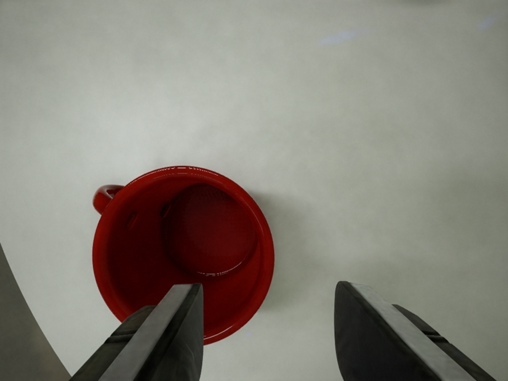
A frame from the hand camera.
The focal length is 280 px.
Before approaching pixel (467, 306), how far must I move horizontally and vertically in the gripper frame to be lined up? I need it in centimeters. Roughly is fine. Right: 16 cm; down: 6 cm.
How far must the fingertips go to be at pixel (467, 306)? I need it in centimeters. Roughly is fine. 23 cm.
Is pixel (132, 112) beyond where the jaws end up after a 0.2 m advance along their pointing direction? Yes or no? No.
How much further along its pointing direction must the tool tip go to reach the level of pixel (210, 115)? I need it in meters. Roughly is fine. 0.15 m.
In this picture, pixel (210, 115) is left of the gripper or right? Left.
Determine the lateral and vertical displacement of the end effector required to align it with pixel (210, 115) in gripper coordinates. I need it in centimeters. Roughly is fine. Left: 4 cm; up: 9 cm.
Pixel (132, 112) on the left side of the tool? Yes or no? Yes.
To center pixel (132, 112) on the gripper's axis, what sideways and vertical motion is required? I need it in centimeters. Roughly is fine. Left: 10 cm; up: 9 cm.
